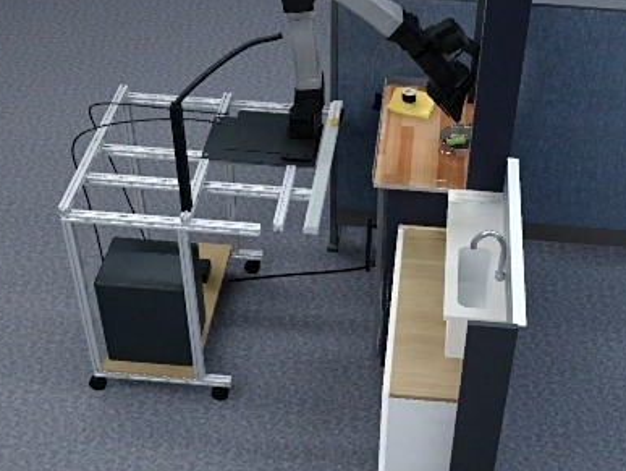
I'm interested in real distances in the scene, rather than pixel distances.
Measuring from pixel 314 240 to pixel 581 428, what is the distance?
93.4cm

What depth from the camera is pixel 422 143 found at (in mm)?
2288

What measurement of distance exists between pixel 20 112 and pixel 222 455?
5.152 feet

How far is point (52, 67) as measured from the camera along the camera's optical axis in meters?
3.623

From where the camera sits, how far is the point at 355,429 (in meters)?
2.444

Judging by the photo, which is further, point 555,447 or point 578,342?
point 578,342

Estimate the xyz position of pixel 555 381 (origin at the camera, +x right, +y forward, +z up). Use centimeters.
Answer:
(61.3, 253.9, -36.7)

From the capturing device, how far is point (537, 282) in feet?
9.176

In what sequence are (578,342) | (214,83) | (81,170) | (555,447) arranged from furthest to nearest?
(214,83)
(578,342)
(555,447)
(81,170)

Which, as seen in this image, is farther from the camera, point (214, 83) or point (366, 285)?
point (214, 83)

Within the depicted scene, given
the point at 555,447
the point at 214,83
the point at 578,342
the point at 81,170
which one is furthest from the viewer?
the point at 214,83

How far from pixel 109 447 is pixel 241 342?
0.427m

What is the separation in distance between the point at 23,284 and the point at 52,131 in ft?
2.287

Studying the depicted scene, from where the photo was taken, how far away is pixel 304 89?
7.194 feet

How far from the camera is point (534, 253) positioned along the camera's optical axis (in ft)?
9.462

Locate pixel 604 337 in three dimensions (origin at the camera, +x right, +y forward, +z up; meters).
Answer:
(0.770, 2.643, -0.270)

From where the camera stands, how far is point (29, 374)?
258.9 centimetres

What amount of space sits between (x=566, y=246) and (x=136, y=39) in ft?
5.914

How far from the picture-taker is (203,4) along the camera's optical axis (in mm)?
3956

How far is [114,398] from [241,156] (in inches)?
27.85

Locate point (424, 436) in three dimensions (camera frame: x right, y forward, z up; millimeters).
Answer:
(218, 1980, -388)

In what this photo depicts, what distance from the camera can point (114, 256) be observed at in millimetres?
2389
